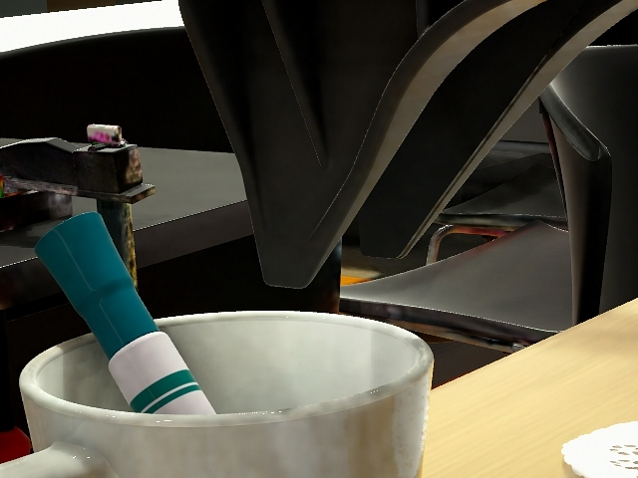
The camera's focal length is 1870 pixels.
1. Is distance camera to the spot at [338, 392] smaller than 84 cm? (Y/N)
Y
2. Of the spot at [588, 216] and the spot at [569, 2], which one is farther from the camera?
spot at [588, 216]
3. Estimate the camera's range to the spot at [206, 88]. (Unit: centimeters) Leave out the unit.
166.3
4. Depth reading at the spot at [244, 97]? (Unit: centimeters) Leave out the unit.
41.6
5. Need to know if the spot at [56, 38] is further from the camera than the spot at [300, 340]. (Y/N)
Y
6. Straight-line distance, the spot at [206, 88] to the spot at [338, 392]? (Unit: centimeters) Leave out the unit.
121.0
